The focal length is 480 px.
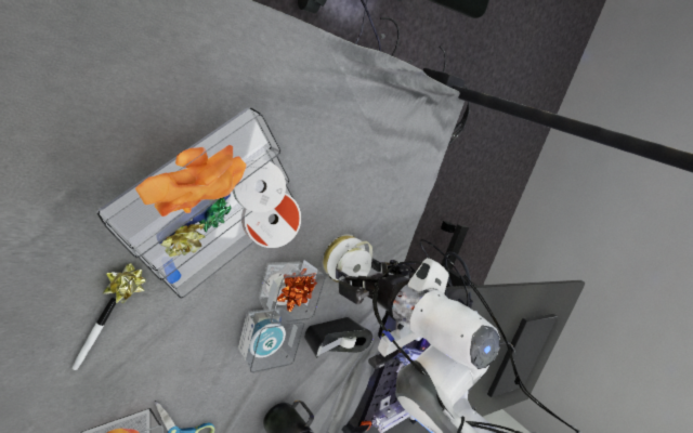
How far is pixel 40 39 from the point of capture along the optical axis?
1.871 ft

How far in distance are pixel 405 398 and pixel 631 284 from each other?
6.749 ft

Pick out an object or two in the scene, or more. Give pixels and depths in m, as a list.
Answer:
- black mug (288,421): 1.052 m
- black tape dispenser (322,340): 1.017 m
- red ribbon bow (292,284): 0.883 m
- crumpled orange cloth (221,165): 0.644 m
- white spool (356,261): 0.995 m

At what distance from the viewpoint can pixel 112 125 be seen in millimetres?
656

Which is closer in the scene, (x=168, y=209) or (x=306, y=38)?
(x=168, y=209)

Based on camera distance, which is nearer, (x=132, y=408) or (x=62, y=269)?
(x=62, y=269)

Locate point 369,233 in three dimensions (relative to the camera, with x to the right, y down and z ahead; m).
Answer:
(0.052, 0.037, 1.064)

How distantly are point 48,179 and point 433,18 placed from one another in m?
1.619

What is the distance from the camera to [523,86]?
7.916ft

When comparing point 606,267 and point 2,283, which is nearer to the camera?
point 2,283

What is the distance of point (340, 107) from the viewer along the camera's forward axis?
2.872 feet

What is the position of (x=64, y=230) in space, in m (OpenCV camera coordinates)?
(-0.397, 0.019, 0.673)

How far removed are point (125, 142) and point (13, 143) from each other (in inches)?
5.12

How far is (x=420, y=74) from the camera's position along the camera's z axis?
0.961 metres

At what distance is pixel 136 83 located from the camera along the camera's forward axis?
65.4 centimetres

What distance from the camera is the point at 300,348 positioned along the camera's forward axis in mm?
1078

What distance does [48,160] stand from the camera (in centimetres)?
62.6

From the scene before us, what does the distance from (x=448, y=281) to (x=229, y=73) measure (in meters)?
1.208
